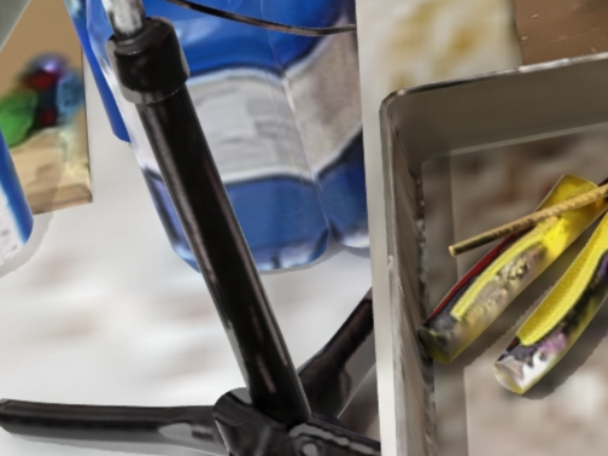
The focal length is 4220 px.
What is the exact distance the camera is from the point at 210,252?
9.438ft

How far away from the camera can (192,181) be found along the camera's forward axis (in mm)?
2834

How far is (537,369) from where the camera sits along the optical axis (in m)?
1.593

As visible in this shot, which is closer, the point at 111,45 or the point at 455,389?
the point at 455,389

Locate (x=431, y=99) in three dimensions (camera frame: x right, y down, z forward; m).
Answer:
(0.051, -0.052, 1.697)

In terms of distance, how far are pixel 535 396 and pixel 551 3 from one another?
0.232m

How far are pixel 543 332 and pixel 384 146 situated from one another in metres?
0.117

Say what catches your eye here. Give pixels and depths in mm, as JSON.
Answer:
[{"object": "wooden skewer", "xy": [457, 247], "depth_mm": 1636}, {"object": "black stand", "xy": [300, 405], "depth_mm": 2989}]

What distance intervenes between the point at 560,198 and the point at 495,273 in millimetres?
45

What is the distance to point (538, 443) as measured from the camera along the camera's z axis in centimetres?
157.9

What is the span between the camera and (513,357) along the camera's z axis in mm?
1593

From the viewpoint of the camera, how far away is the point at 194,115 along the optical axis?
9.226 ft

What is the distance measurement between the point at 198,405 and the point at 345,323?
0.132m

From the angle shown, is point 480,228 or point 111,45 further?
point 111,45

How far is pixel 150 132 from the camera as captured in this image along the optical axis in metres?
2.807

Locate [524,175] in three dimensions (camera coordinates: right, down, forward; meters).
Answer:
(0.088, -0.021, 1.693)

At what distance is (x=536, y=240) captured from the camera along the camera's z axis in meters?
1.638
